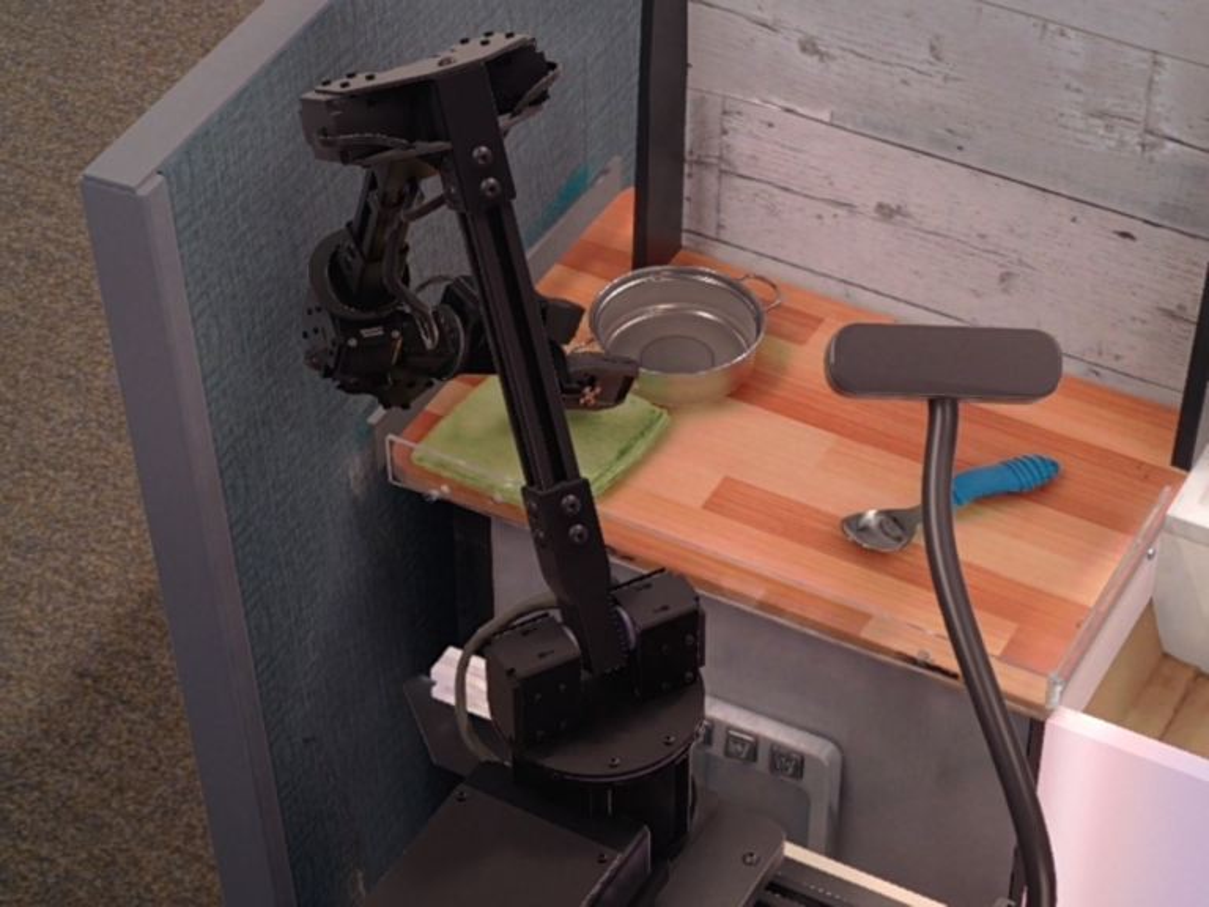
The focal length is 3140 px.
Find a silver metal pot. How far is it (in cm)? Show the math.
Pixel: (706, 309)
Opposite edges: (599, 292), (753, 360)
Size in pixels = √((753 - 599)² + (360 - 292)²) = 168 px
Real size ≈ 9.8 cm
Depth = focal length · real size / size in pixels = 3140 · 9.8 / 168 = 183.2 cm
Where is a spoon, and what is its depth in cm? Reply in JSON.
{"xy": [1027, 474], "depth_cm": 168.3}
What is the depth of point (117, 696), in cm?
231.1
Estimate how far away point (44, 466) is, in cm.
250.2
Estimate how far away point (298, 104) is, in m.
1.60
